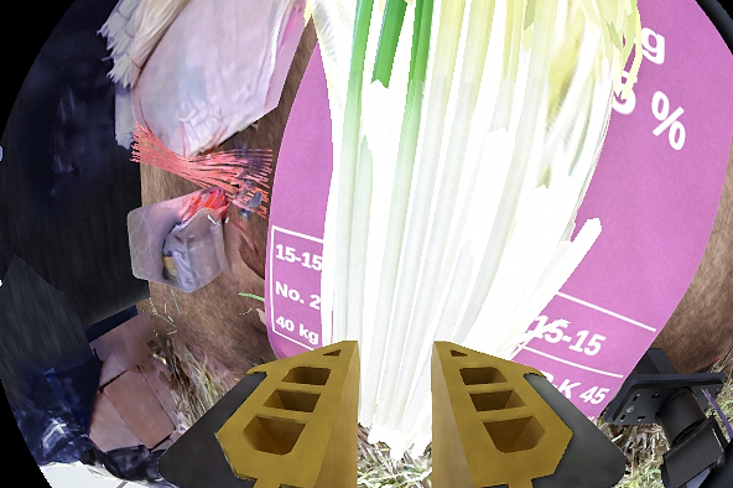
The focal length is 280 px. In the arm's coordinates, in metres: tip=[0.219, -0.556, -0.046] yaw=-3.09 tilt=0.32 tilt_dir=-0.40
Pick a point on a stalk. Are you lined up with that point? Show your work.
Stalk: pixel (420, 71)
Spot straight below the gripper: (422, 295)
Gap right in the picture ≈ -0.004 m
Gap up in the picture ≈ 0.098 m
Picture right, in the arm's axes = (cos(yaw), sin(yaw)) = (cos(-3.09), sin(-3.09)) = (-0.999, -0.052)
Picture up, in the arm's axes = (-sin(yaw), cos(yaw)) = (0.052, -0.999)
Move = gap right × picture right + gap up × picture up = -0.004 × (-0.999, -0.052) + 0.098 × (0.052, -0.999) = (0.009, -0.098) m
Target = tip + move = (0.219, -0.556) + (0.009, -0.098) = (0.228, -0.654) m
Distance to move = √(0.009² + (-0.098)²) = 0.098 m
Lined up (within 0.02 m)? 0.098 ≥ 0.02, so no
